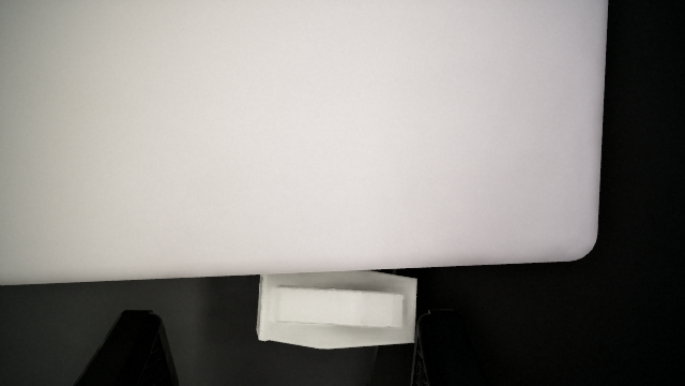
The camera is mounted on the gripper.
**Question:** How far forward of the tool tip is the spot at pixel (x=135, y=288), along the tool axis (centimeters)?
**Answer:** 2.1 centimeters ahead.

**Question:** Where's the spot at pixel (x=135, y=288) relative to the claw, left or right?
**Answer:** My answer: left.

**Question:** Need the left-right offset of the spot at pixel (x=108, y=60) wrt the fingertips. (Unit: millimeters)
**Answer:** It's 22 millimeters to the left.

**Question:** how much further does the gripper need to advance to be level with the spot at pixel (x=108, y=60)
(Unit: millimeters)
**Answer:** Close to 8 millimeters.

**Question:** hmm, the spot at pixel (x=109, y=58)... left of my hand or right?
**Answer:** The answer is left.

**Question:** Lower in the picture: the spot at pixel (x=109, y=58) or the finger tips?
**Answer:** In the picture, the finger tips appear lower than the spot at pixel (x=109, y=58).

